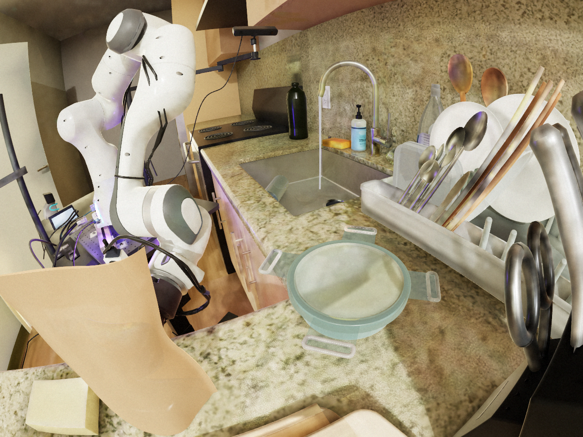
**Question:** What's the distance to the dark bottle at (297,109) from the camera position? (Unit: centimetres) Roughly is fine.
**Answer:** roughly 111cm

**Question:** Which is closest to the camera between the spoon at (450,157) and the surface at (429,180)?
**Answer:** the spoon at (450,157)

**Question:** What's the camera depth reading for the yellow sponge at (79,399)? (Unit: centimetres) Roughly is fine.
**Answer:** roughly 16cm

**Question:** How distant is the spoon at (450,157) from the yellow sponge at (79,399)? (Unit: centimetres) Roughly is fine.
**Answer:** roughly 52cm

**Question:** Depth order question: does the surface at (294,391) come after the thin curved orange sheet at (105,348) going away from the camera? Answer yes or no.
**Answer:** yes

